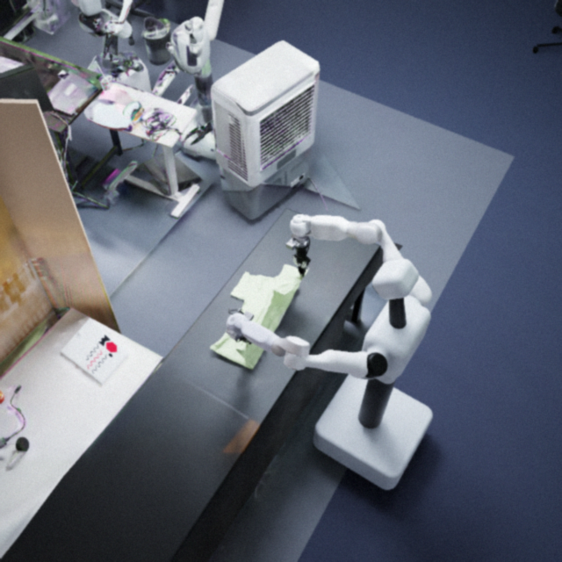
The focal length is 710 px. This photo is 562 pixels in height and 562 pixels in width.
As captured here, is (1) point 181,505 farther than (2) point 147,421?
No

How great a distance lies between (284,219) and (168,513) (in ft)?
5.69

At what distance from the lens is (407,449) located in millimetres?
3751

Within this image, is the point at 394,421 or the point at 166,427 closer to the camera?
the point at 166,427

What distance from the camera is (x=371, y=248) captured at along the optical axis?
12.830 feet

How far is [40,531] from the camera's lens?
9.928ft

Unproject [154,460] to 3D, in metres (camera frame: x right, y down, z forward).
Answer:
(-0.573, 0.817, 3.212)

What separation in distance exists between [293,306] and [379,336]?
806mm

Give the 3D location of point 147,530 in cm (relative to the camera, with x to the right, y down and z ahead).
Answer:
(-57.6, 107.4, 303.5)

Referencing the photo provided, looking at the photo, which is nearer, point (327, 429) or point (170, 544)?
point (170, 544)

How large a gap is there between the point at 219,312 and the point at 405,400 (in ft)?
3.77

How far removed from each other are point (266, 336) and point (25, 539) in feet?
4.44

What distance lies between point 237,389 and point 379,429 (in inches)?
34.87

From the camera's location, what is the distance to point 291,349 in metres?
2.80

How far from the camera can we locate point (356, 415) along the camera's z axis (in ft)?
12.64

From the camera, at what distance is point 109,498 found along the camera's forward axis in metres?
3.11

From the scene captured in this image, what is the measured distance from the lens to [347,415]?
3850mm

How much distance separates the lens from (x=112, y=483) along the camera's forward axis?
10.339 ft

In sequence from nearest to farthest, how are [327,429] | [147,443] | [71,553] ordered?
[71,553]
[147,443]
[327,429]

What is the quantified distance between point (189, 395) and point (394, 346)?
3.464 ft

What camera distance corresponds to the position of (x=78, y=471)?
10.441ft

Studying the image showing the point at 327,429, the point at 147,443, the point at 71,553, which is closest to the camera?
the point at 71,553

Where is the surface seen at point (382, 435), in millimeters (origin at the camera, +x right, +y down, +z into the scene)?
(544, 832, 3789)
